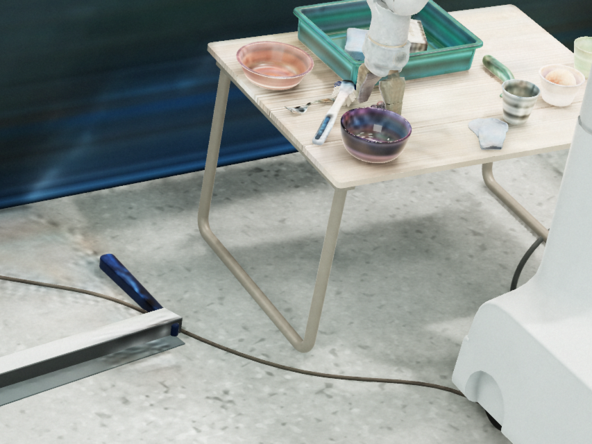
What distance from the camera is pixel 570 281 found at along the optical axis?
4041 mm

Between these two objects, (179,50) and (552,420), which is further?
(179,50)

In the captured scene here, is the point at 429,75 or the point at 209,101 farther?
the point at 209,101

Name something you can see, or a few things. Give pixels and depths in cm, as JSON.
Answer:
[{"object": "striped container", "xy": [517, 96], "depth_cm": 437.5}, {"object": "long green vegetable", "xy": [504, 75], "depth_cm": 448.9}, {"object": "orange red bowl", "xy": [282, 71], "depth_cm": 441.9}, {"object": "grey cloth", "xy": [491, 134], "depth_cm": 428.0}, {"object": "dark purple bowl", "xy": [367, 133], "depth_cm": 421.1}]

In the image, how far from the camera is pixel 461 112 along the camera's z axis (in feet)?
14.343

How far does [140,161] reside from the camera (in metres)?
4.822

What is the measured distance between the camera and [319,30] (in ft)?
14.592

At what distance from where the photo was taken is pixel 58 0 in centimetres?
448.0

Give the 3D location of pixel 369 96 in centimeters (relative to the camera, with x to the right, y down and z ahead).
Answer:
(15.2, -25.8, 437.9)

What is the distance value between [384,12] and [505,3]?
3.581 ft

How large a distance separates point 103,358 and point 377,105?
74.8 centimetres

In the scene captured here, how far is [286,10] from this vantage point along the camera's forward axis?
482.0 cm

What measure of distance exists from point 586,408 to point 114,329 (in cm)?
98.5

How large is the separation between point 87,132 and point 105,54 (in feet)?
0.627

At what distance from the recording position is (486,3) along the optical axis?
513.3 centimetres

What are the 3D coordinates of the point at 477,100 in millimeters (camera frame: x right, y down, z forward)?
(378, -252, 4422)

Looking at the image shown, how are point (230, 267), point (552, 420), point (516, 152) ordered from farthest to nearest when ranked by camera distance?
point (230, 267), point (516, 152), point (552, 420)

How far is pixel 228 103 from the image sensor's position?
4.869m
